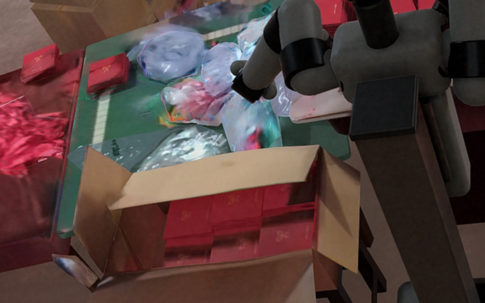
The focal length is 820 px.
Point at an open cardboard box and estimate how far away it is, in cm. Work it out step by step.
Position in the image: (302, 276)
Edges: (73, 223), (359, 223)
Apparent span = 359 − 73 = 286 px
Physical span ≈ 72.9 cm
Depth = focal length × physical span ÷ apparent span = 820 × 72.9 ÷ 286 = 209.0 cm
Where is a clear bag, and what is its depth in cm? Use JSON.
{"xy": [189, 96], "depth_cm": 265.0}
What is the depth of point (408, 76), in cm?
139.2
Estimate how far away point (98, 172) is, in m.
2.239
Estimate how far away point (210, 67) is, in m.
2.699
